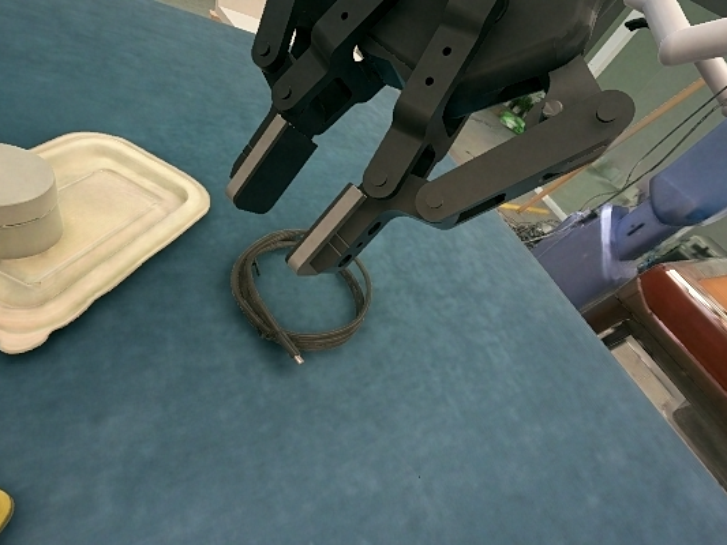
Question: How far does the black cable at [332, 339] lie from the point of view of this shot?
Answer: 0.264 m

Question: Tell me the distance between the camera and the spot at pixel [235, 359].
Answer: 0.238 m

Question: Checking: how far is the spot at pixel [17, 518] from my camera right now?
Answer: 0.153 m

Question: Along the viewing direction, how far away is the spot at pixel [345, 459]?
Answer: 0.227 m

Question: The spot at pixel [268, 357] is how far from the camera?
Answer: 0.248 m

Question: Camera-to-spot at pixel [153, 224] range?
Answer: 0.276 m

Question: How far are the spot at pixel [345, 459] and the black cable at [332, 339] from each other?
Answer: 0.081 m

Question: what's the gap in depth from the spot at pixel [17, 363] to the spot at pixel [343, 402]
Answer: 0.064 m

